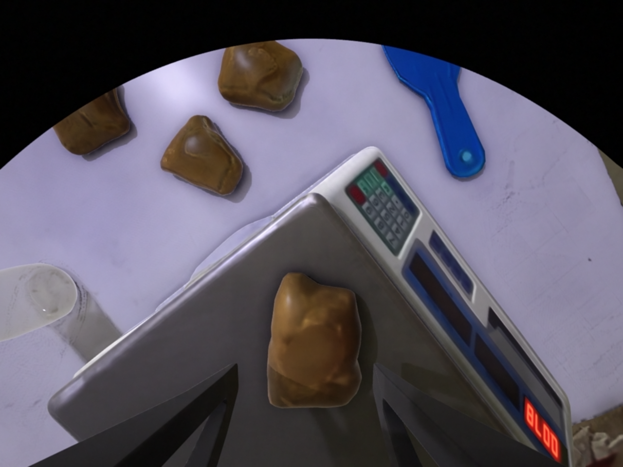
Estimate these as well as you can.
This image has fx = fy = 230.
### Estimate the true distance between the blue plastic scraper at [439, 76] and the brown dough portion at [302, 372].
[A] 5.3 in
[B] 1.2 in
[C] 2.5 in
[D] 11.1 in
[D]

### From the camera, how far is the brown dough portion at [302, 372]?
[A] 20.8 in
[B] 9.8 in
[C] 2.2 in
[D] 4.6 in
[D]

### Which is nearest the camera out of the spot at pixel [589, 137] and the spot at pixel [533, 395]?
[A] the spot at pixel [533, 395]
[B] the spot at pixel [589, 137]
[B]

